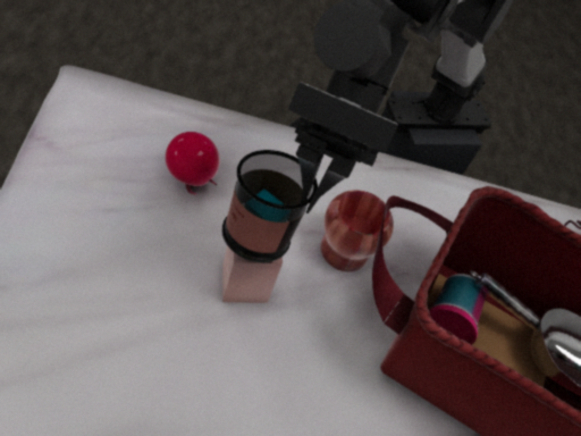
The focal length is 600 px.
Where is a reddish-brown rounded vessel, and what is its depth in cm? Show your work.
Position in the image: (361, 226)
Opposite edges: (341, 271), (359, 189)
Apparent size = √((359 − 341)² + (271 − 189)²) = 84 px
Actual size ≈ 12.1 cm
Distance from the camera = focal length × actual size / apparent size = 600 × 12.1 / 84 = 86.4 cm
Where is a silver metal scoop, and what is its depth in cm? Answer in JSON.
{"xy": [562, 342], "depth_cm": 82.9}
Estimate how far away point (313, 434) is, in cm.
72.6
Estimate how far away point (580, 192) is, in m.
2.211
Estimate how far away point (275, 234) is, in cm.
66.9
